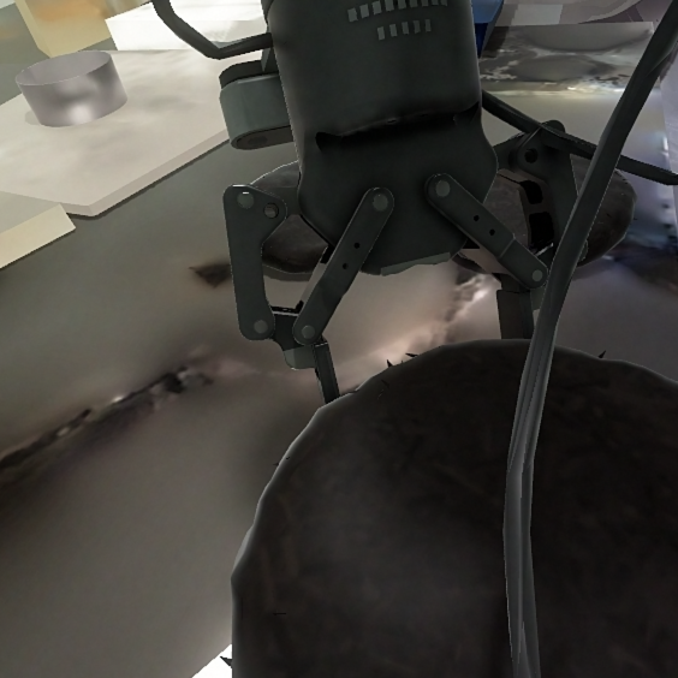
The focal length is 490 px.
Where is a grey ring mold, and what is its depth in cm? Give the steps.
Pixel: (69, 96)
Opposite edges: (29, 103), (118, 73)
Size in pixels = √((118 − 29)² + (103 − 73)²) = 94 px
Physical size ≈ 15.5 cm
Distance from the camera = focal length × physical size / size in pixels = 490 × 15.5 / 94 = 80.8 cm
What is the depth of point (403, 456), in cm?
17.7
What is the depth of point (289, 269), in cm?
51.7
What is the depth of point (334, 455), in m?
0.181
